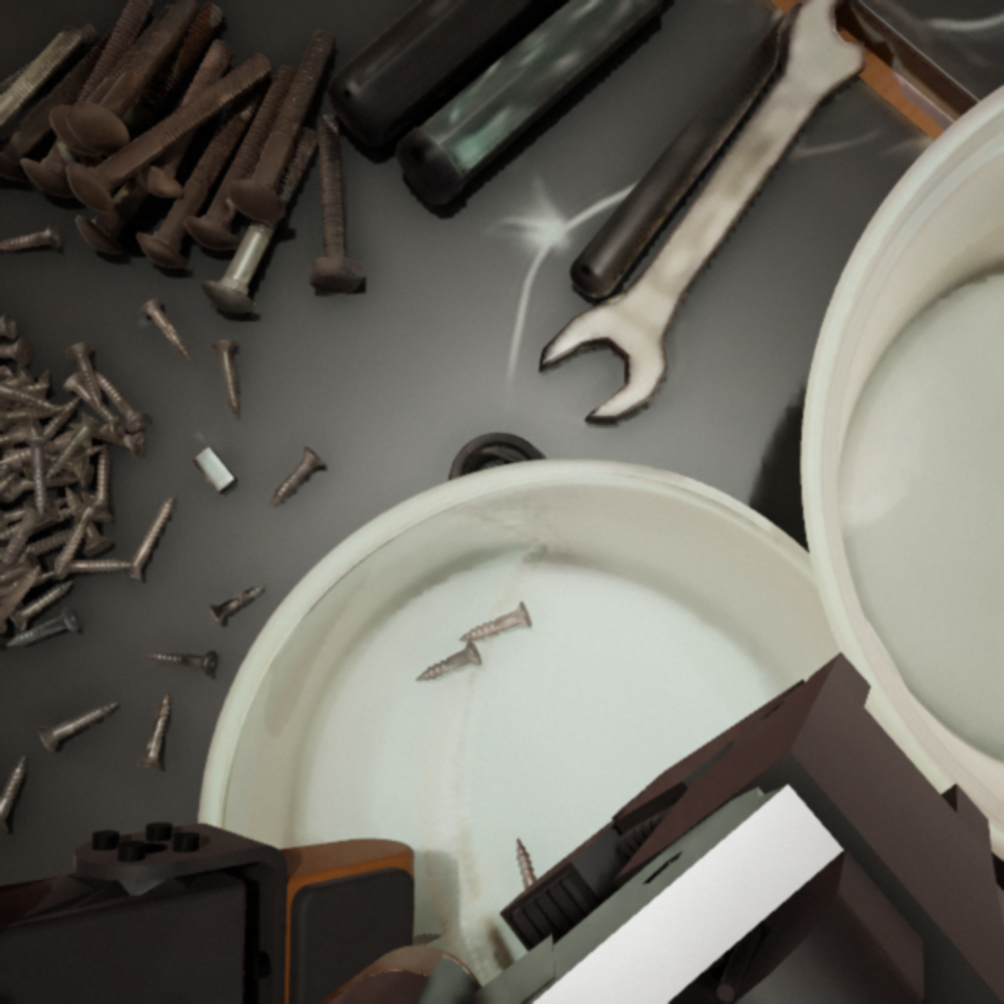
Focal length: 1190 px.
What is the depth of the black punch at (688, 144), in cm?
31.2
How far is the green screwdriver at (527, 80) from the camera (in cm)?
29.3
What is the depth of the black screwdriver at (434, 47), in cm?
28.0
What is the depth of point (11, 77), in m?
0.313
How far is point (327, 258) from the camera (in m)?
0.296
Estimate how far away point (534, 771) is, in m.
0.281
